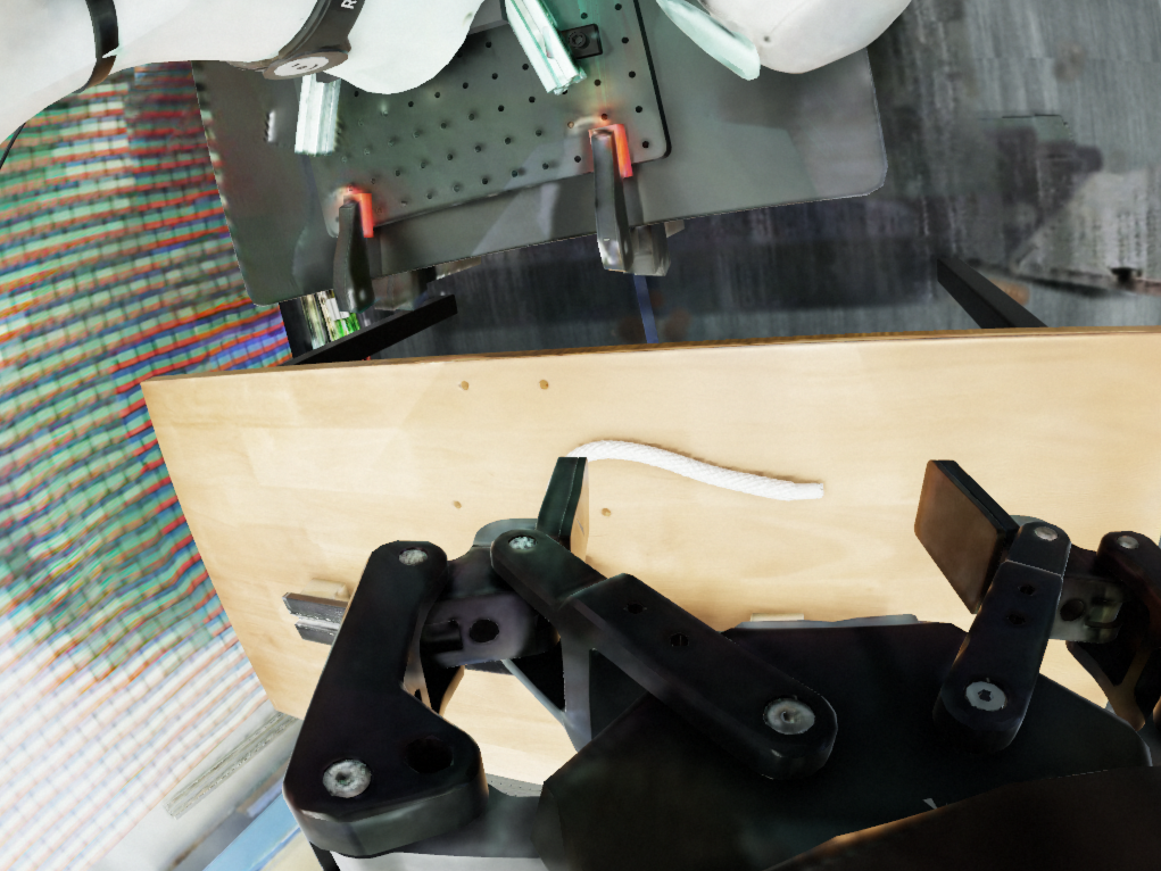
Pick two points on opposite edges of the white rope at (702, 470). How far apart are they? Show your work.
Real span ~ 20.9 cm
Edge pixels: (581, 446), (823, 495)
Apparent span = sqrt((823 - 581)**2 + (495 - 446)**2) = 247 px
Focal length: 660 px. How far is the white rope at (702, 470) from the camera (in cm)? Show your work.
Distance = focal length * real span / apparent span = 660 * 20.9 / 247 = 55.8 cm
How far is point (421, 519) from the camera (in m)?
0.672
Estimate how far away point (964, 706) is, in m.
0.066
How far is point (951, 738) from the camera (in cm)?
6.6
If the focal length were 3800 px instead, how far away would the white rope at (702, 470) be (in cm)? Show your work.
Distance = focal length * real span / apparent span = 3800 * 20.9 / 247 = 321.5 cm
